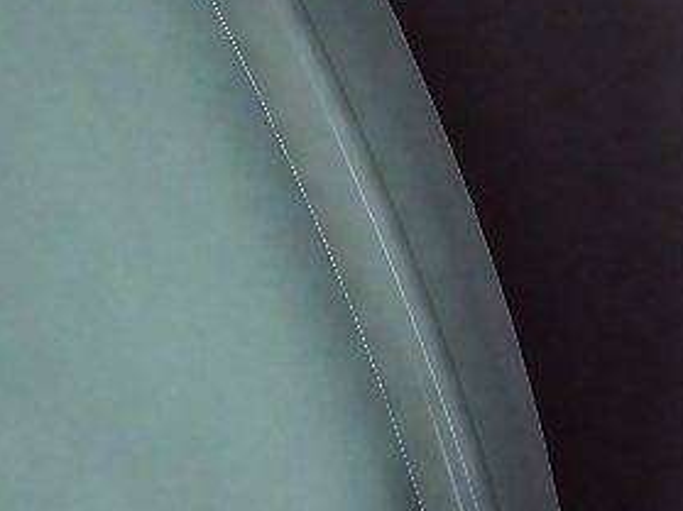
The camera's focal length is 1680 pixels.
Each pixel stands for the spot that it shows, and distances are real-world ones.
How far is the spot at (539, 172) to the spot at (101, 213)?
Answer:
They're about 0.029 m apart.
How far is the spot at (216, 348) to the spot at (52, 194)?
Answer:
They're about 0.014 m apart.
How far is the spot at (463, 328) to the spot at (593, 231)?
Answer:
They're about 0.026 m apart.
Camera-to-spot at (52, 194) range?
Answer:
Close to 0.106 m.
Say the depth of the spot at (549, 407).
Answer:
It's 0.097 m away.
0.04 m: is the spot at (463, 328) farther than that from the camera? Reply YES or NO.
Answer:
YES
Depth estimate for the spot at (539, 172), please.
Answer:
I'd estimate 0.091 m.
